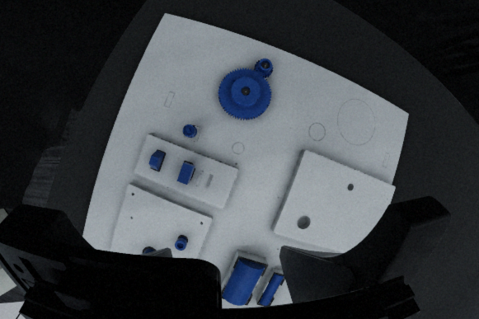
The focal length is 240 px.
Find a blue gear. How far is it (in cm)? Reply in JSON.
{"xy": [252, 103], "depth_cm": 26.0}
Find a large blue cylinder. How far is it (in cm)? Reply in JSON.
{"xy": [241, 288], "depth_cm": 23.6}
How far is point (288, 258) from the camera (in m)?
0.128
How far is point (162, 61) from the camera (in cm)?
28.3
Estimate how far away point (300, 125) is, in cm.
27.8
